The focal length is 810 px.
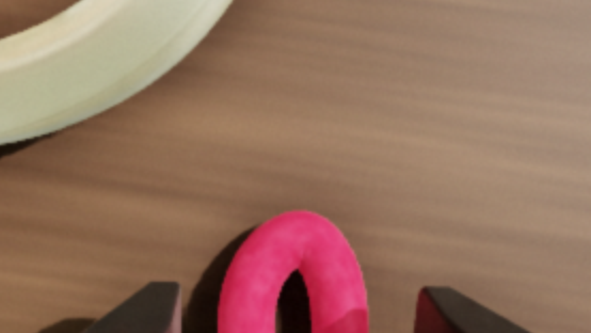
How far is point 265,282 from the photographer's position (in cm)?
11.6

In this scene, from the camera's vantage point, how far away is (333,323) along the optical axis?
117 millimetres

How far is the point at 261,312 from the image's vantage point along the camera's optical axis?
115 mm

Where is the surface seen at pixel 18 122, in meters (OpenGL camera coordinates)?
(-0.038, 0.006, -0.110)

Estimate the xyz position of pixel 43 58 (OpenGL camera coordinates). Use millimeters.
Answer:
(-35, 15, -111)

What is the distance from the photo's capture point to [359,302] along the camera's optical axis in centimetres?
11.8

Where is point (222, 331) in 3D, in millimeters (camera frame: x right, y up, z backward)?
(-10, -24, -115)

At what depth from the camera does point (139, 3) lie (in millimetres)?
113

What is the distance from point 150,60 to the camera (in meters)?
0.11

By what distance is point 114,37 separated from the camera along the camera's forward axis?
0.11 metres

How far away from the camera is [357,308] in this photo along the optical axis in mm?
118

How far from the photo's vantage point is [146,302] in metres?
0.10
